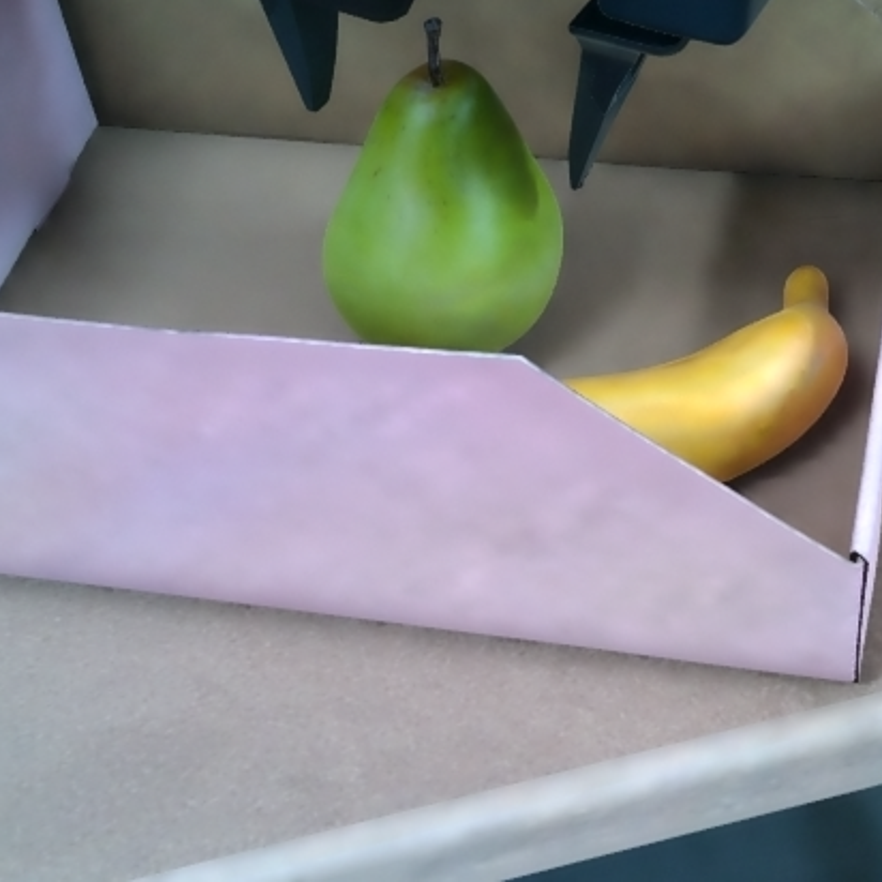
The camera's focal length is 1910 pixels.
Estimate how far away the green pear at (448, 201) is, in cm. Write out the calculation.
Actual size ≈ 6.8 cm
Edge pixels: (357, 161), (562, 252)
Size in pixels = √((562 - 357)² + (252 - 161)²) = 224 px
Depth = focal length · actual size / size in pixels = 1910 · 6.8 / 224 = 58.0 cm
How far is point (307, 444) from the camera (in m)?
0.477
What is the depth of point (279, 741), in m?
0.510
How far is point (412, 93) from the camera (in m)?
0.558
